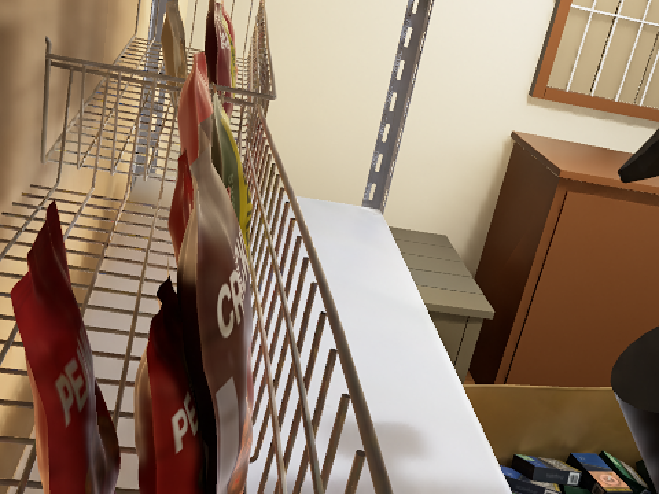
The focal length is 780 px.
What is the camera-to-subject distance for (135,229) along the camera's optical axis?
3.286 feet

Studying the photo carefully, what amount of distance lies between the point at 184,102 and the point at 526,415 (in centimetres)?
85.4

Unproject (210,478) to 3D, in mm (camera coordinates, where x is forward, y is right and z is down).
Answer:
(235, -35, 69)

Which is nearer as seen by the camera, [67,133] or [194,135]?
[194,135]

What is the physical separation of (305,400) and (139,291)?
22.8 cm

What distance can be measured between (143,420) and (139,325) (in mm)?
586

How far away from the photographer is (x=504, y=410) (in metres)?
1.143

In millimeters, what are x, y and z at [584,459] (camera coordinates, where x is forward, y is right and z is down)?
(1189, 390, 325)

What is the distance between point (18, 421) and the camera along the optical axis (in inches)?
27.10

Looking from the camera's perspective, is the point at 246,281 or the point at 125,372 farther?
the point at 125,372

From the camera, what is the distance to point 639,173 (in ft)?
1.924

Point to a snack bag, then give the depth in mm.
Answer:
[179,441], 214 mm

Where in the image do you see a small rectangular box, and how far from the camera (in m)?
[610,485], 1.142 m

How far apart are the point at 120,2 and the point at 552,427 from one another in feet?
2.777

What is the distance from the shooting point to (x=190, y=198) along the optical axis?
348 mm

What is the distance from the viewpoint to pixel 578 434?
119.8 cm

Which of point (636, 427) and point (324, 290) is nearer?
point (636, 427)

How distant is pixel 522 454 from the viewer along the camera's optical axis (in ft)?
3.905

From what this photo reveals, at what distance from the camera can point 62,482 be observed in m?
0.198
